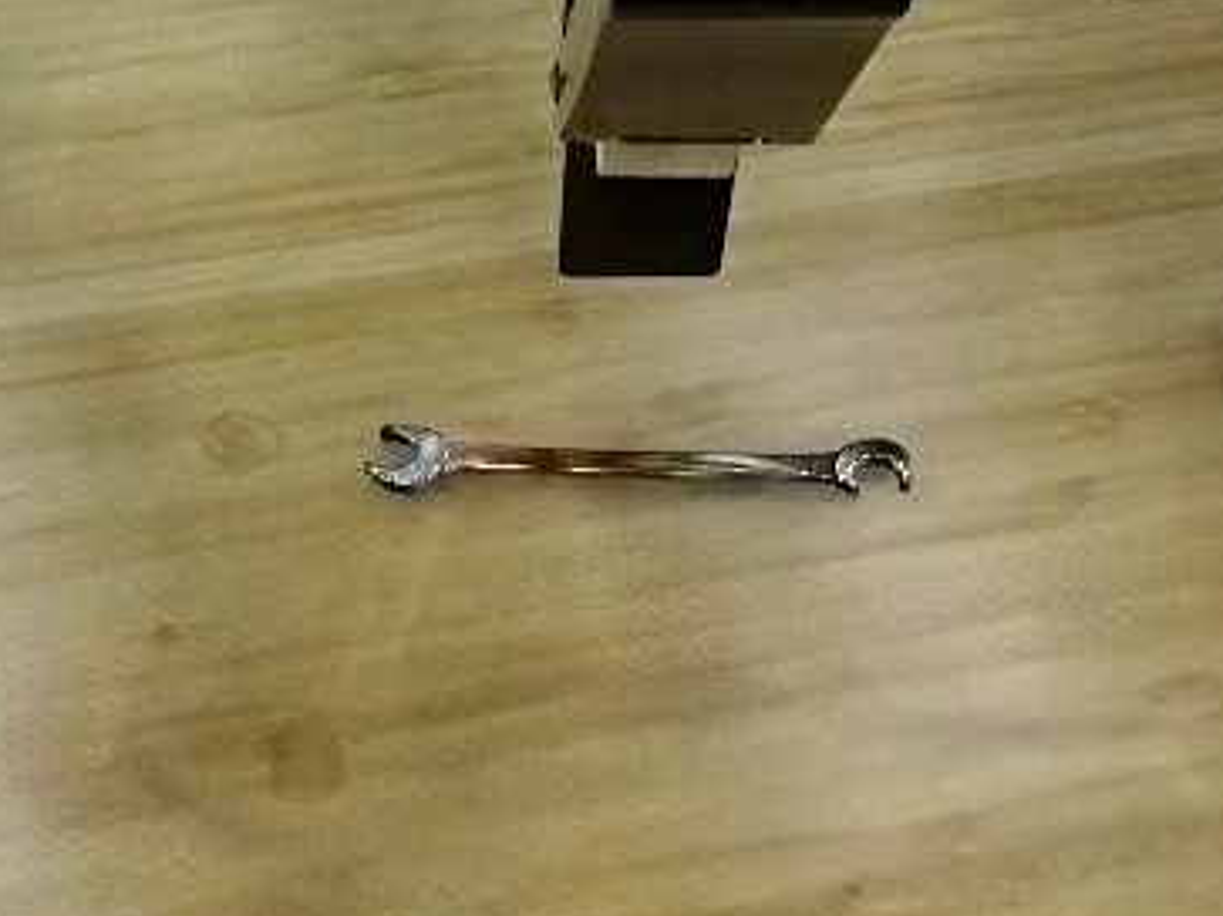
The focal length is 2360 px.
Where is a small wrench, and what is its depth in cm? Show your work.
Location: (594, 466)
Edges: (411, 459), (912, 463)
Size in pixels = √((912 − 411)² + (463 − 459)²) = 501 px
Physical size ≈ 8.1 cm
Depth = focal length × physical size ÷ size in pixels = 2360 × 8.1 ÷ 501 = 38.2 cm
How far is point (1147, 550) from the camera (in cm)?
37.5
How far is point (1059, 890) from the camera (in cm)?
33.6
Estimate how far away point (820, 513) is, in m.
0.38
